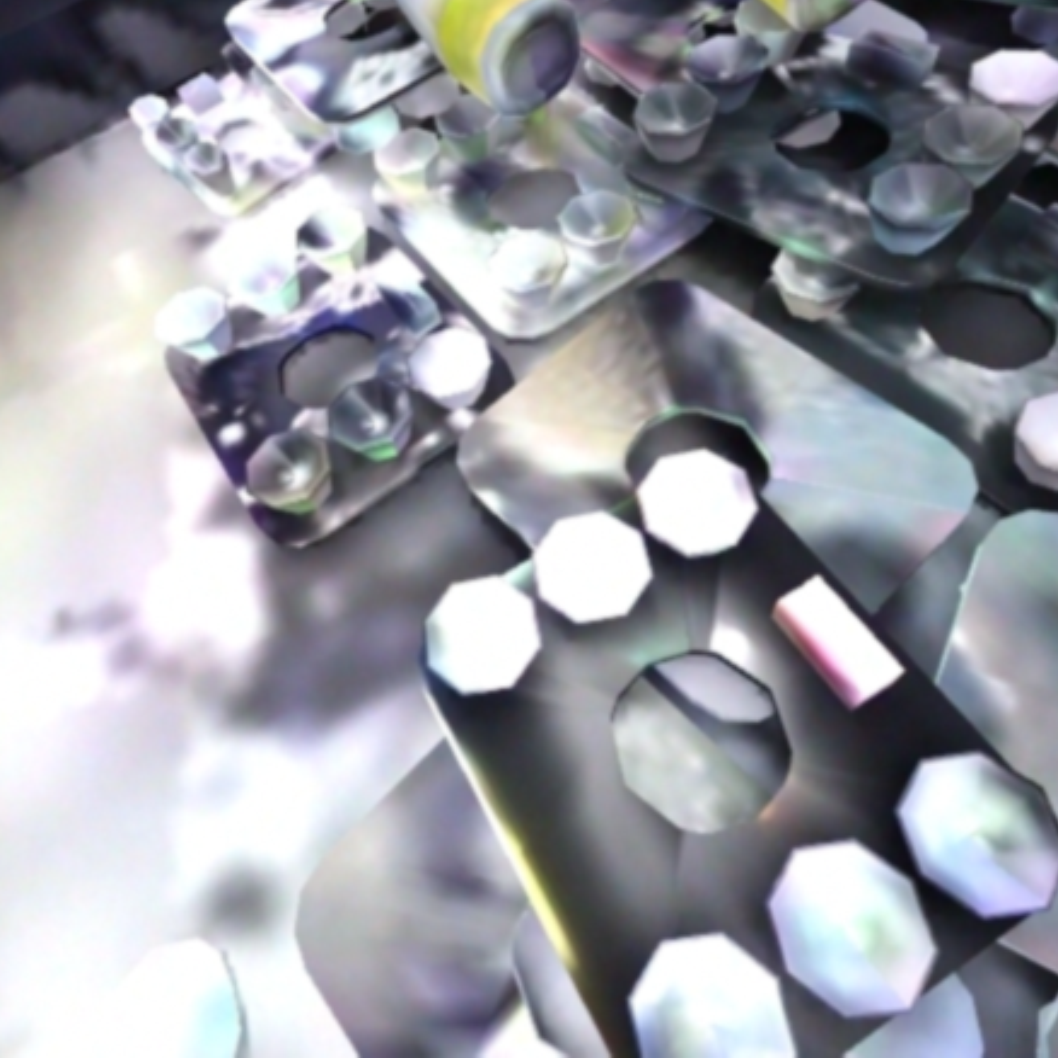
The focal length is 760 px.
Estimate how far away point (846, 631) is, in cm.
6.4
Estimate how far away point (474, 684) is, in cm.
6.5
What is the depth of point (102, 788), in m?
0.08
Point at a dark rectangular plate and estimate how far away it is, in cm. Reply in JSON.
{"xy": [846, 875], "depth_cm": 5.5}
